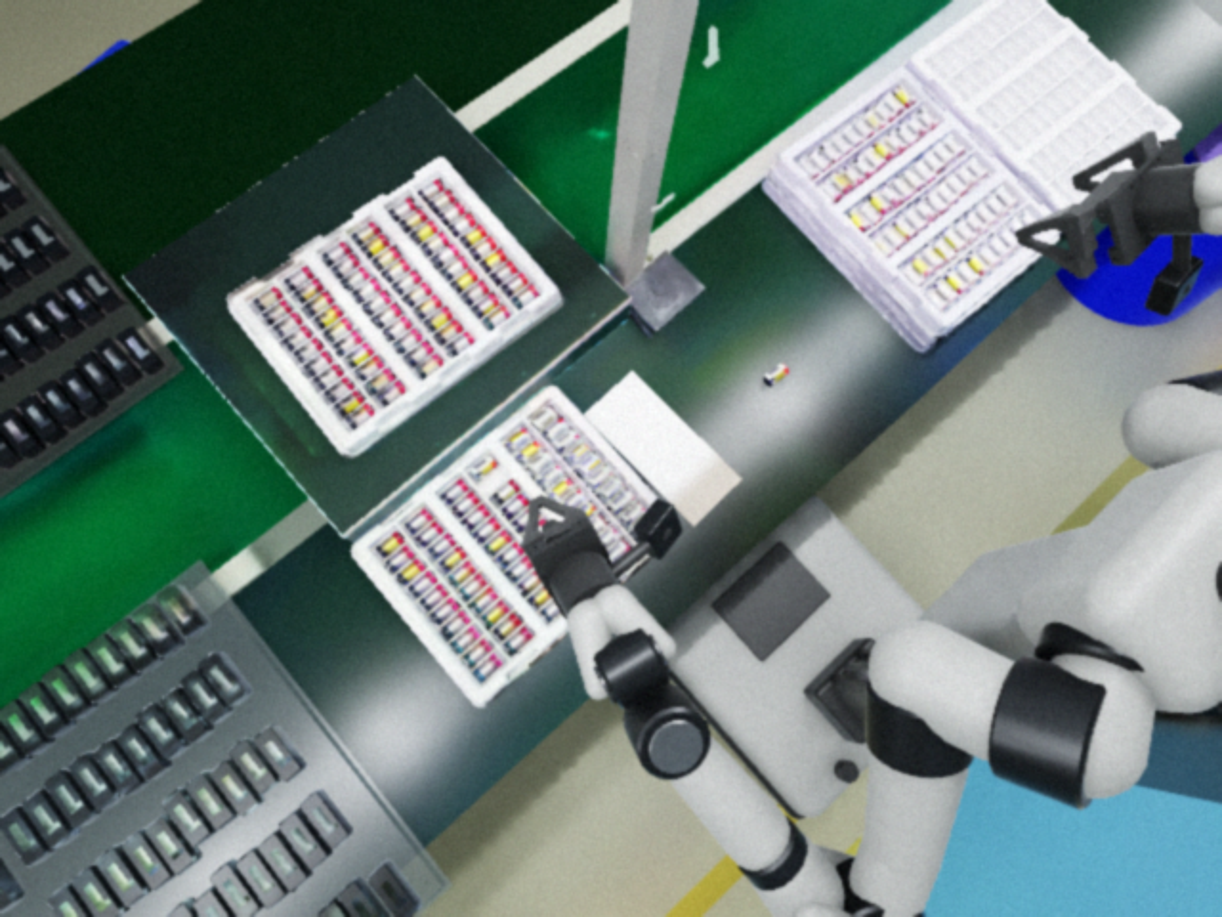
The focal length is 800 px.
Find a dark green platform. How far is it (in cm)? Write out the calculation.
Pixel: (449, 426)
Opposite edges: (236, 412), (517, 180)
Apparent size = √((517 − 236)² + (412 − 180)²) = 364 px
Actual size ≈ 48.5 cm
Distance from the camera = focal length × actual size / apparent size = 800 × 48.5 / 364 = 106.6 cm
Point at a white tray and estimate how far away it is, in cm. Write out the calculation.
Pixel: (373, 335)
Opposite edges: (284, 381), (501, 223)
Apparent size = √((501 − 284)² + (381 − 223)²) = 268 px
Actual size ≈ 34.7 cm
Distance from the camera = focal length × actual size / apparent size = 800 × 34.7 / 268 = 103.6 cm
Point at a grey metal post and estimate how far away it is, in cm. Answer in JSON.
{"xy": [625, 213], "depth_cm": 98.5}
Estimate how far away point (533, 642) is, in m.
1.006
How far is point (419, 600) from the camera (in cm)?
102.2
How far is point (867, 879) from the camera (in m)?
0.711
